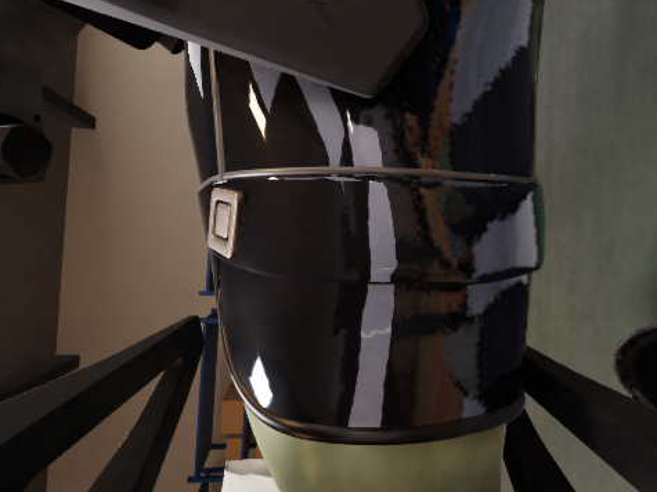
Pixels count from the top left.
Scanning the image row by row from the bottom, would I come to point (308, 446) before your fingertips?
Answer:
Yes.
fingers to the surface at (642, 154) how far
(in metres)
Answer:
It's 0.24 m.
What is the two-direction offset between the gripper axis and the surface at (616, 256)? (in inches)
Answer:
Aligning the claw with the surface at (616, 256) in the gripper's frame takes 8 in to the right and 1 in down.
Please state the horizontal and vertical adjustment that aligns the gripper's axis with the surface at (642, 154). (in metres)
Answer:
Go 0.20 m to the right and 0.04 m up.
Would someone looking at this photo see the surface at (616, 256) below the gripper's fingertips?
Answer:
No.
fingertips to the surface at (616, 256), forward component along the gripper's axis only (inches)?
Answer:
4 in ahead.
